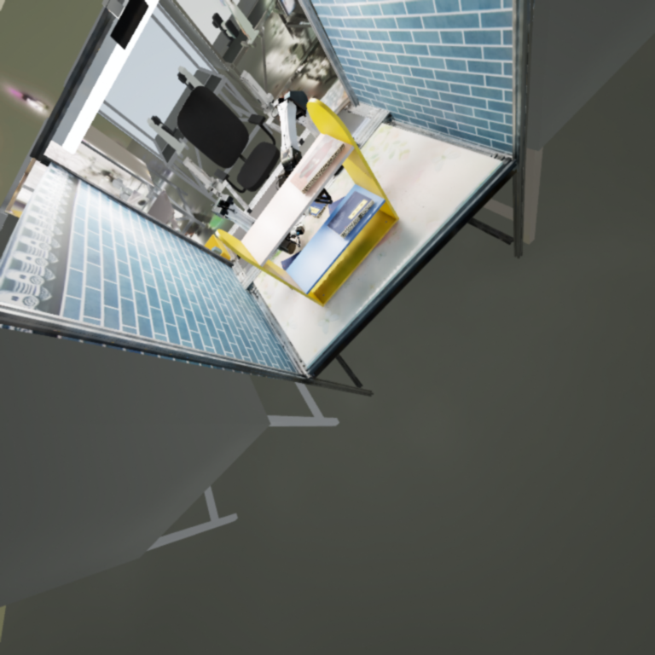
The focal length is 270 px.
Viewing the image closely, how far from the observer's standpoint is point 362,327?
121.4 centimetres

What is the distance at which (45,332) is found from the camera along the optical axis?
0.566 m

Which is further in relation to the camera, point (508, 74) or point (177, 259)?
point (177, 259)

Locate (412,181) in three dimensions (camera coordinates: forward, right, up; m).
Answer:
(1.193, 0.374, 0.645)

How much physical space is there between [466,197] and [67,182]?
157.2 cm

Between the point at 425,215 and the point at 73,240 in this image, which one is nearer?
the point at 73,240

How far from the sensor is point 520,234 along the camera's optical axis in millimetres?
1390

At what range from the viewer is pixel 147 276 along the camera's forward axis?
0.977 meters

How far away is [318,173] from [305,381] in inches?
33.26

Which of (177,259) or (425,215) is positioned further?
(177,259)

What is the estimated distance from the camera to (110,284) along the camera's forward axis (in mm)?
807

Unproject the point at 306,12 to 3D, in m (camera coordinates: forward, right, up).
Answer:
(1.209, -0.093, 1.407)

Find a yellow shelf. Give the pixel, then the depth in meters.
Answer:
[319, 275], 1.143 meters

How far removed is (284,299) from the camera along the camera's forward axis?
143.7 cm

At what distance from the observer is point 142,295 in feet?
2.883

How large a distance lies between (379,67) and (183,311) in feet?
4.355

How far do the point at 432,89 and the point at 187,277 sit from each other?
1.260 meters

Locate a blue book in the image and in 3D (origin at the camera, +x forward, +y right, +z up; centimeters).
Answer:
(351,215), at (111.0, 10.0, 46.0)

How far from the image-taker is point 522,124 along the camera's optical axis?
0.866 m
